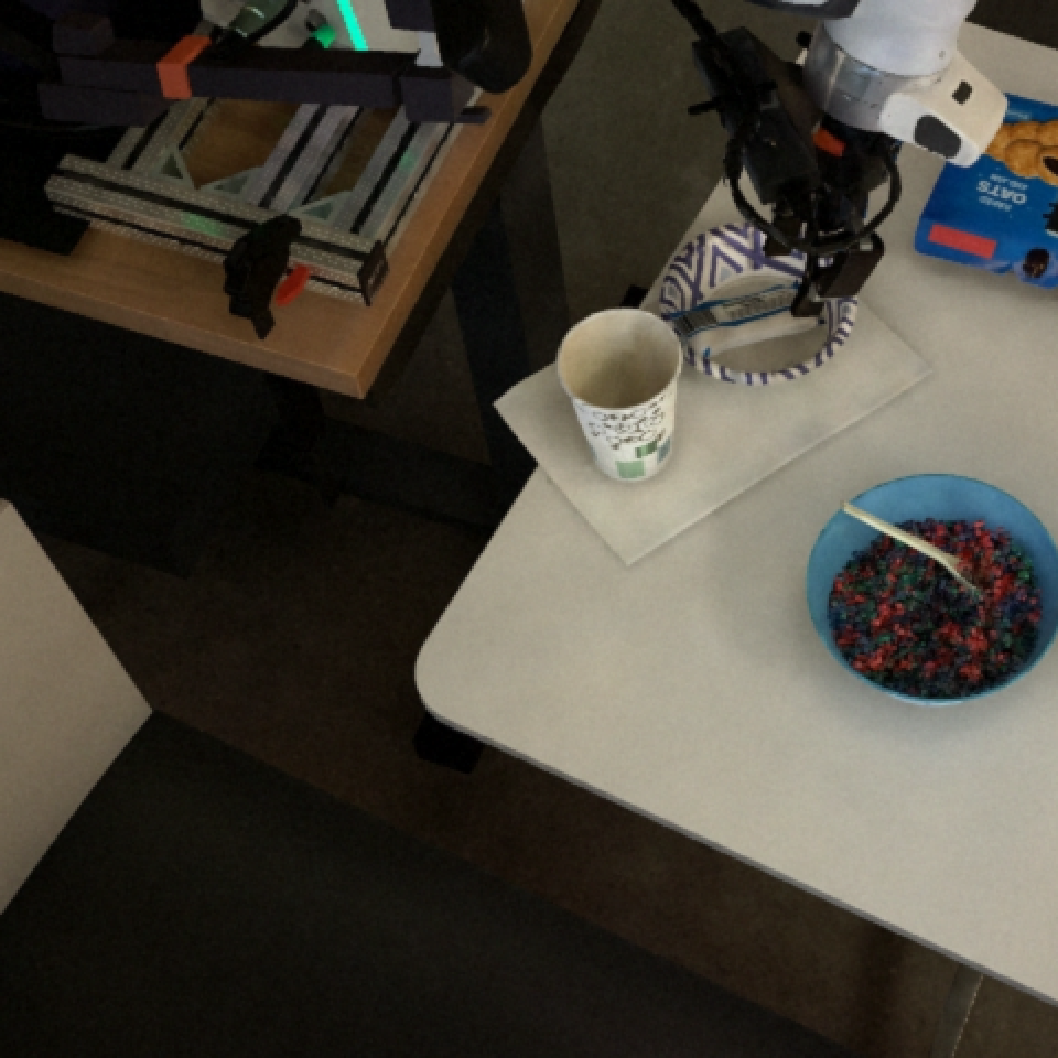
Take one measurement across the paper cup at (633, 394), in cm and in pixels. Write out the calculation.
Physical span ≈ 7.8 cm
Opposite edges: (567, 394), (676, 394)
Apparent span = 676 − 567 = 109 px
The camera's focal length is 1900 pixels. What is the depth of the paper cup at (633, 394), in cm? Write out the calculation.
Depth = focal length × physical span ÷ apparent span = 1900 × 7.8 ÷ 109 = 136.0 cm
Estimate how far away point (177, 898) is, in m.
1.531
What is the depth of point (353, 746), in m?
2.147
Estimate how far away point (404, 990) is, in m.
1.484
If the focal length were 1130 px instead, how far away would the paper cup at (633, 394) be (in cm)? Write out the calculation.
Depth = focal length × physical span ÷ apparent span = 1130 × 7.8 ÷ 109 = 80.9 cm
